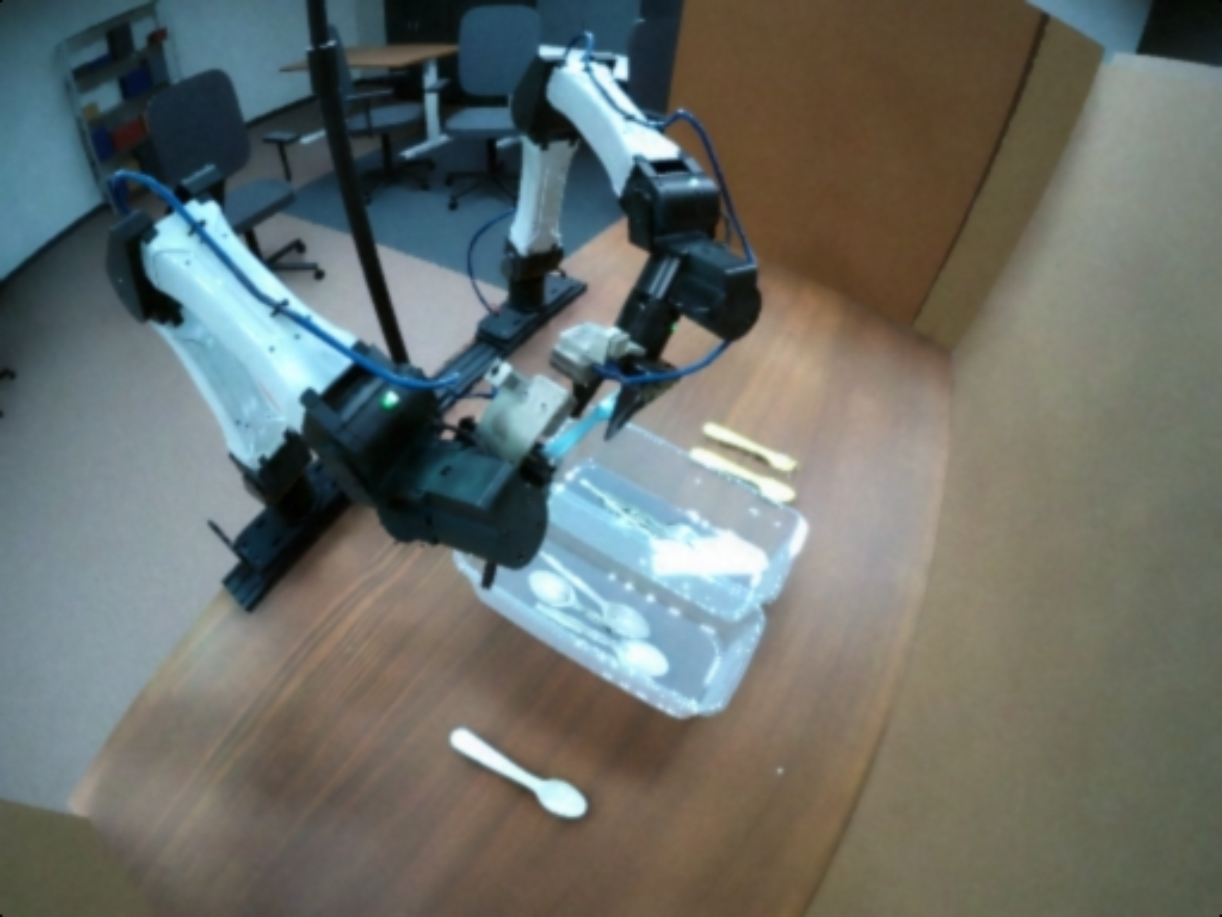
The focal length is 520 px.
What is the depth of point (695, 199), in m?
0.423
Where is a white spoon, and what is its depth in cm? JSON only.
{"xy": [655, 662], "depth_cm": 55.3}
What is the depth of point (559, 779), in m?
0.475
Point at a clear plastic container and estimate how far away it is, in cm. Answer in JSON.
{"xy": [707, 641], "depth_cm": 58.3}
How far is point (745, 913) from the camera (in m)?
0.391
